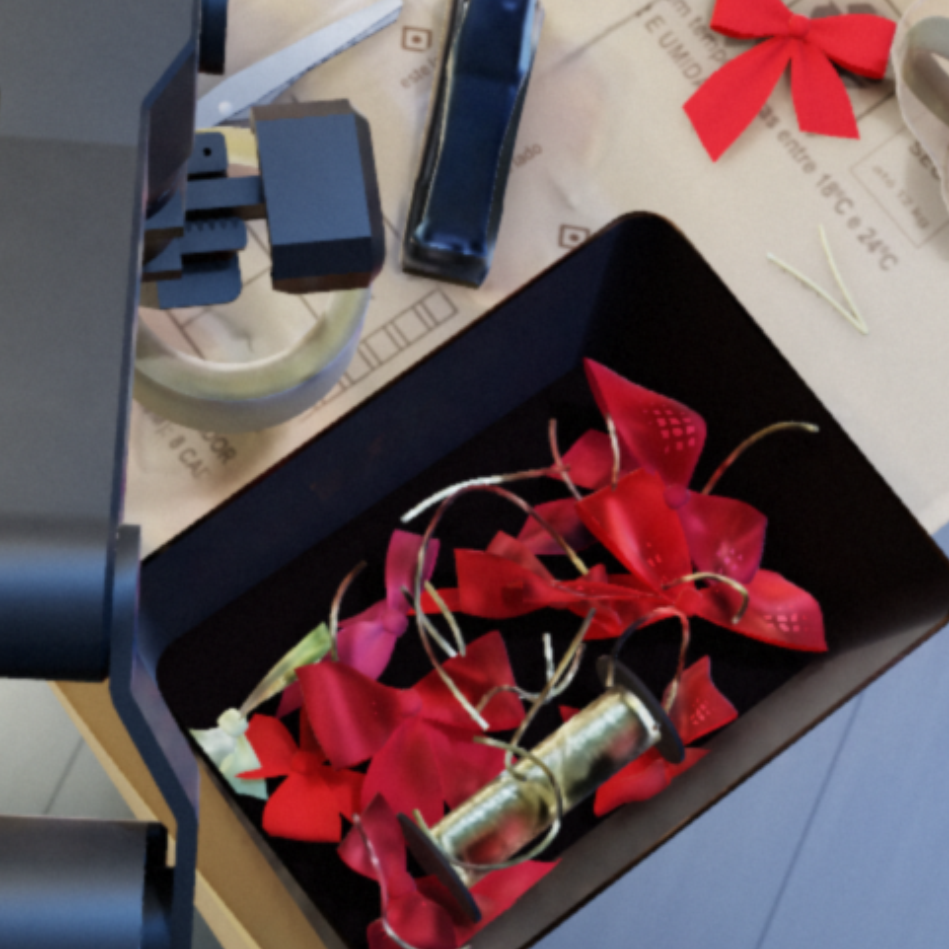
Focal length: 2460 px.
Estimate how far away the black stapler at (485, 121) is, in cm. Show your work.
Physical size: about 3.9 cm
Edge pixels: (428, 109), (518, 128)
Size in the image = sqrt((518 - 428)^2 + (128 - 109)^2) = 92 px
Depth = focal length * physical size / size in the image = 2460 * 3.9 / 92 = 104.3 cm
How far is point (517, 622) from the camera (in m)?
1.002
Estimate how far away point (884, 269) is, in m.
1.059
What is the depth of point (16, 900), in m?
0.564
